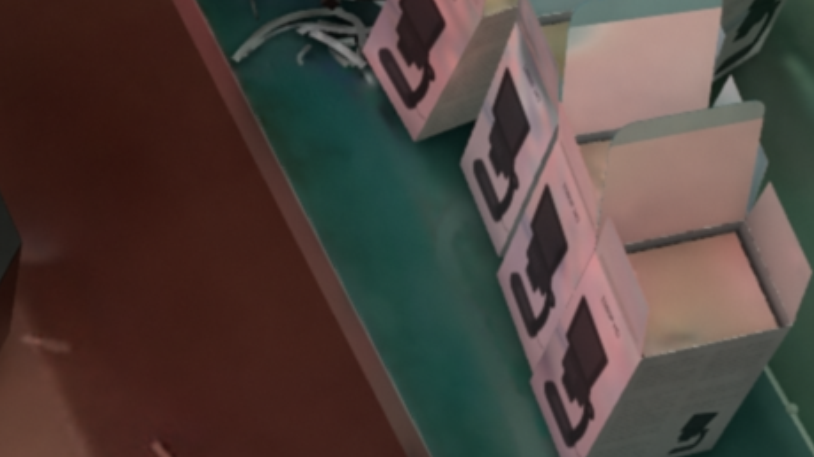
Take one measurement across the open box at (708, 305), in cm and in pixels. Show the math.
Real span ≈ 18.1 cm
Edges: (587, 265), (787, 332)
Span in pixels = sqrt((787 - 587)^2 + (332 - 265)^2) = 211 px
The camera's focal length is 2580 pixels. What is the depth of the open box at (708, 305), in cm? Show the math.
Distance from the camera = focal length * real span / span in pixels = 2580 * 18.1 / 211 = 221.3 cm
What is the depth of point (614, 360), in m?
2.206
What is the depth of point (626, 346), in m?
2.177
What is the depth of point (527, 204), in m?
2.380
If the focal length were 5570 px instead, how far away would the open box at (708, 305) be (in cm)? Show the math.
Distance from the camera = focal length * real span / span in pixels = 5570 * 18.1 / 211 = 477.8 cm
